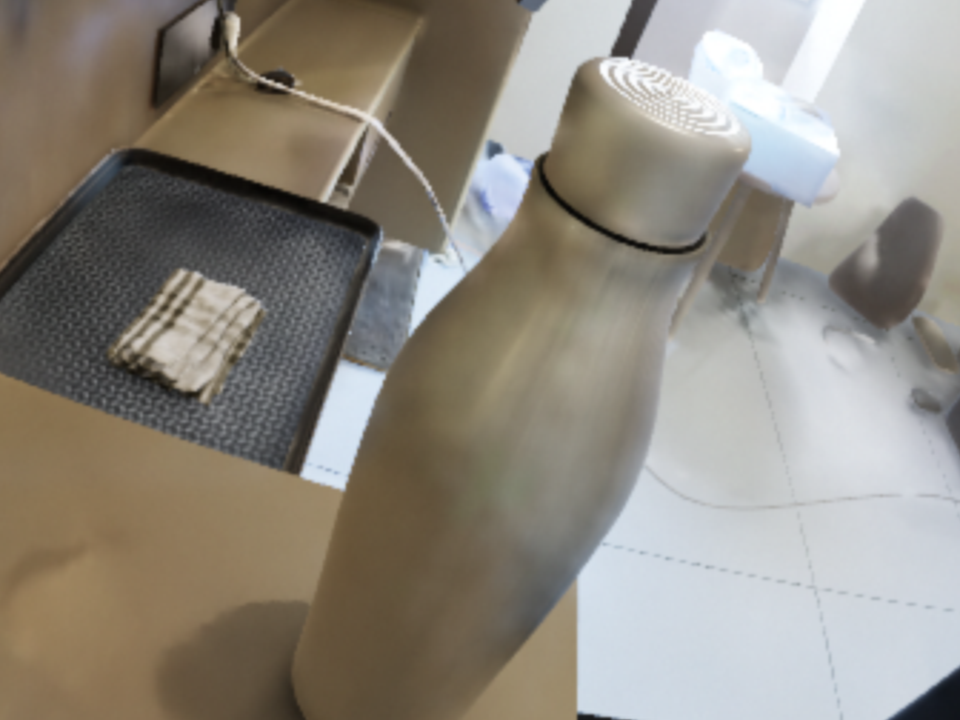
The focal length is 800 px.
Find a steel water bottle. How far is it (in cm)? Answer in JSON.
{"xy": [444, 581], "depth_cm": 23.4}
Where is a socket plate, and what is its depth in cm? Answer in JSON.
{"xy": [195, 24], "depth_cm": 84.2}
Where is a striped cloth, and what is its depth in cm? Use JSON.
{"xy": [192, 312], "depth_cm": 61.1}
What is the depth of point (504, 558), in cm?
22.4
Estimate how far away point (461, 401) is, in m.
0.211
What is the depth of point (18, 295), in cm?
57.5
